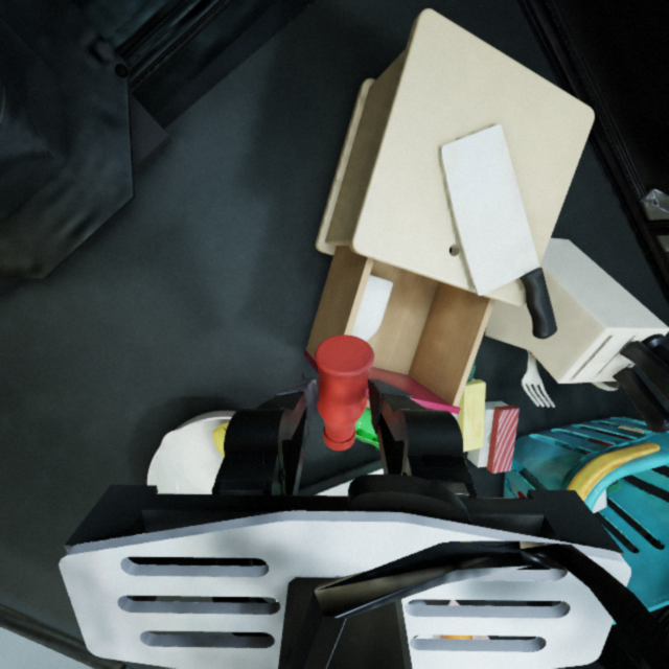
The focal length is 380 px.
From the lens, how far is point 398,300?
0.369 metres

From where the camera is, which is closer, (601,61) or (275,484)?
(275,484)

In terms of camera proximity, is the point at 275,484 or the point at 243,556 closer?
the point at 243,556

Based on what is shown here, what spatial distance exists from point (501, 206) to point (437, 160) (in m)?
0.056

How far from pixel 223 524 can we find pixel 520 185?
0.928ft

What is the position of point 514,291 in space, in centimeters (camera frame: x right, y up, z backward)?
(13.6, 3.3, -29.1)

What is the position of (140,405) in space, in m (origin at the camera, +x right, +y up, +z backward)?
(-0.171, -0.062, -0.338)

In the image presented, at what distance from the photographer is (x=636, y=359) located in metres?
0.302

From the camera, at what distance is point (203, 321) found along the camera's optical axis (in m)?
0.338

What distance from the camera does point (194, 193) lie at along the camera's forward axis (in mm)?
315

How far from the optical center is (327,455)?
1.319 ft

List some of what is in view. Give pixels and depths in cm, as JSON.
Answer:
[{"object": "fork", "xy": [530, 379], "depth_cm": 36.4}, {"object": "red striped block", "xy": [501, 446], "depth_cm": 42.3}, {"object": "white cleaver", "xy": [489, 209], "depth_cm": 26.3}, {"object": "red toy", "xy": [349, 369], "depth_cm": 19.1}]

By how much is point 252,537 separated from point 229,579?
0.017 m

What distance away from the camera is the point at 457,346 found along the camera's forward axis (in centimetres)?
32.7

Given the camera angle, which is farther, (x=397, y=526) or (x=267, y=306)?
(x=267, y=306)

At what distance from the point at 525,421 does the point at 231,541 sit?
0.457m

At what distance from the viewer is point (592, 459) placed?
0.357m

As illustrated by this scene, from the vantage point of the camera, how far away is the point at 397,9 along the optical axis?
32.9 cm
